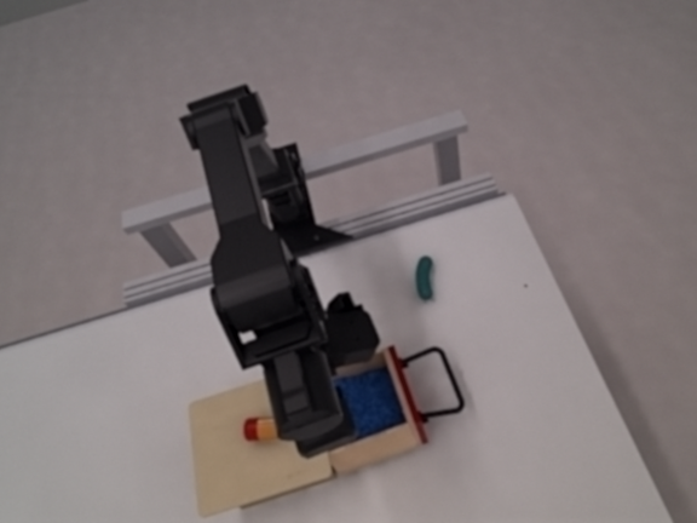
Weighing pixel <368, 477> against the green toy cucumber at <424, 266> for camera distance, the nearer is pixel <368, 477>.
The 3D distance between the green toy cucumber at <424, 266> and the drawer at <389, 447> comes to 28.2 cm.
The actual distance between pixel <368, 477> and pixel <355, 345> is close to 27.1 cm.
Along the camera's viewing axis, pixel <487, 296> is 92.2 cm out.
